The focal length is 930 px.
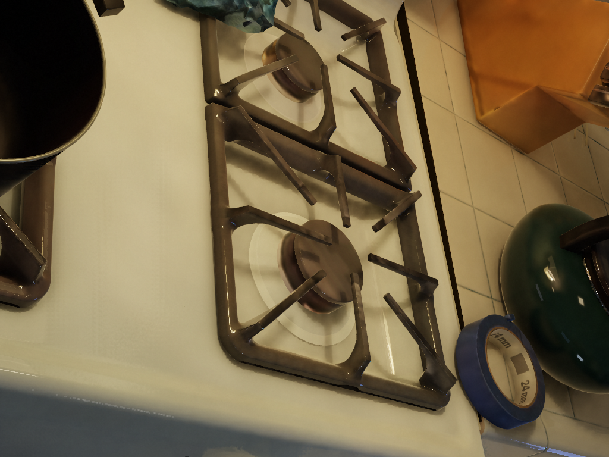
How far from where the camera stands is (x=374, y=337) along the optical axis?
0.865m

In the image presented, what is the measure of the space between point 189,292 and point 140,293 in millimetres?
46

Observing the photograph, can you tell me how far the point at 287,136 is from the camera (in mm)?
848

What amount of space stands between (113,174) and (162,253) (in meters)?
0.068

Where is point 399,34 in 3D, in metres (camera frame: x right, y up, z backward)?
(0.113, 0.230, -1.104)

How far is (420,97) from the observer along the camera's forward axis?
105.0 cm

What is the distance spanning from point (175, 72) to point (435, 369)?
34.2cm

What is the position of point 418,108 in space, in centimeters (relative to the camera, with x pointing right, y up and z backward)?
(12.9, 13.6, -104.7)

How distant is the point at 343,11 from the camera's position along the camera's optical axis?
40.30 inches

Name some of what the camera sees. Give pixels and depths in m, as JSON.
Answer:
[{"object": "blue tape roll", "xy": [476, 340], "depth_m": 0.871}, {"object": "stove grate", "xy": [442, 378], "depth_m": 0.822}]

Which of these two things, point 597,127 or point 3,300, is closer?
point 3,300

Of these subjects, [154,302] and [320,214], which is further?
[320,214]

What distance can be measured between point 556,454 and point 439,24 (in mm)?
539

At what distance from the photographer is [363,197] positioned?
90.4cm

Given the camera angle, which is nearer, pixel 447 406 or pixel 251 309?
pixel 251 309

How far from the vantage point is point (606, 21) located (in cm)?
102.3

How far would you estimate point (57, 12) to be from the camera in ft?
1.904

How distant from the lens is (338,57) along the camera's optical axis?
931 mm
